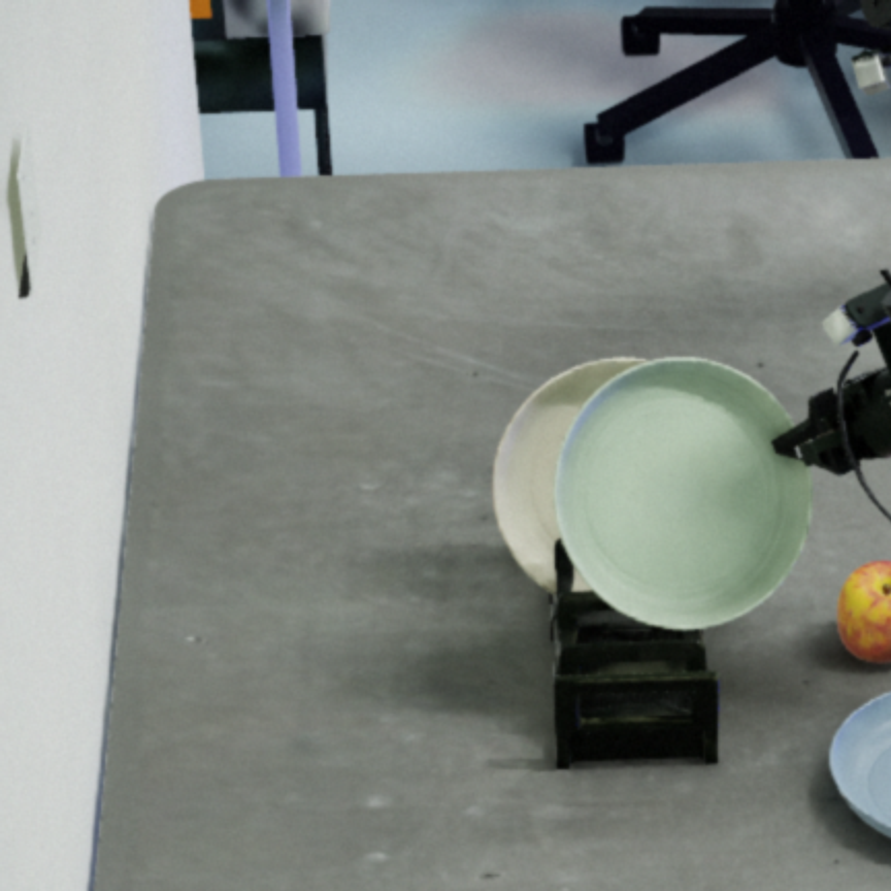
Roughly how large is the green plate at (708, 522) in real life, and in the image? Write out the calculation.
Actual span ≈ 19.7 cm
Edge pixels: (682, 357), (682, 629)
Span in pixels = 629 - 357 = 272 px
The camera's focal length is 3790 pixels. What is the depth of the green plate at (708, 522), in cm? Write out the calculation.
Depth = focal length · actual span / span in pixels = 3790 · 19.7 / 272 = 274.5 cm
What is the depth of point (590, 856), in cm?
266.3
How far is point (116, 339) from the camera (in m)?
3.048
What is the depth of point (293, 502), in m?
3.035
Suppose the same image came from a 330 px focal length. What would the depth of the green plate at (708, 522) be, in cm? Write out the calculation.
Depth = focal length · actual span / span in pixels = 330 · 19.7 / 272 = 23.9 cm
